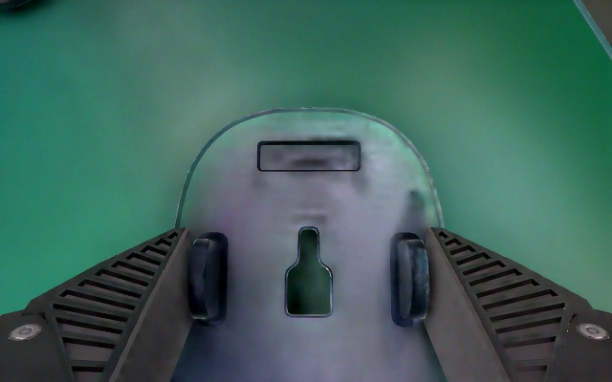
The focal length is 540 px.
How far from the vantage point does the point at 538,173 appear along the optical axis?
0.203 m

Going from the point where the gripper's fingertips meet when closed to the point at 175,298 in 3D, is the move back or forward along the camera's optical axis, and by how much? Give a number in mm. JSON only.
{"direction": "back", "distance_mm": 25}

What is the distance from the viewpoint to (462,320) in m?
0.116

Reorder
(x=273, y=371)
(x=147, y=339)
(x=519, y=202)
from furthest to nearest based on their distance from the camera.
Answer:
1. (x=519, y=202)
2. (x=273, y=371)
3. (x=147, y=339)

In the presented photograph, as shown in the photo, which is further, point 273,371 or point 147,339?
point 273,371

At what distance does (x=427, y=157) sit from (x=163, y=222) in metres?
0.102

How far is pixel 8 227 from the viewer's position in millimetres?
202

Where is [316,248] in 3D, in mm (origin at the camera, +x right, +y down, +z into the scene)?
(4, 21, 199)

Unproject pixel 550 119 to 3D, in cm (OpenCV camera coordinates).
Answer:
(9.3, -2.7, 20.7)

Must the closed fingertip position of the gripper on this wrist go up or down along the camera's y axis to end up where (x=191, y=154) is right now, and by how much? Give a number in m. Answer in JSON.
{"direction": "up", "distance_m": 0.035}

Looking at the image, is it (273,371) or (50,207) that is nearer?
(273,371)

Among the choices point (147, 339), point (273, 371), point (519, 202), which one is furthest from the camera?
point (519, 202)

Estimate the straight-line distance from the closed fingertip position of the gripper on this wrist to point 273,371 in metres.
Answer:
0.034

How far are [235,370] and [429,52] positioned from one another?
0.454 feet

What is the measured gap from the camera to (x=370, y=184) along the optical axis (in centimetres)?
16.8

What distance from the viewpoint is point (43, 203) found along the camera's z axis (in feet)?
0.669

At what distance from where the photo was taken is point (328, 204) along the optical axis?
167 millimetres

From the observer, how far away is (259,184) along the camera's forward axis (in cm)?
16.8

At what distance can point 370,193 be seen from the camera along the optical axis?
16.7 cm

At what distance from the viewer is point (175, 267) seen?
0.436 ft

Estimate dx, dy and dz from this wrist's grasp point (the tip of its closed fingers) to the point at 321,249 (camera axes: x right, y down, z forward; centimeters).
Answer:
(0.4, -0.3, 0.6)

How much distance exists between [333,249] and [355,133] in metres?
0.037

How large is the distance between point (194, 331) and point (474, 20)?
15.8 cm

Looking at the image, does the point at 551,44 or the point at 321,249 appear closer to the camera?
the point at 321,249

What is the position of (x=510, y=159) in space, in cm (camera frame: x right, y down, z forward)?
(7.7, -1.2, 20.4)

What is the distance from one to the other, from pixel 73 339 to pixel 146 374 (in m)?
0.017

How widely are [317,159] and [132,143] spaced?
80mm
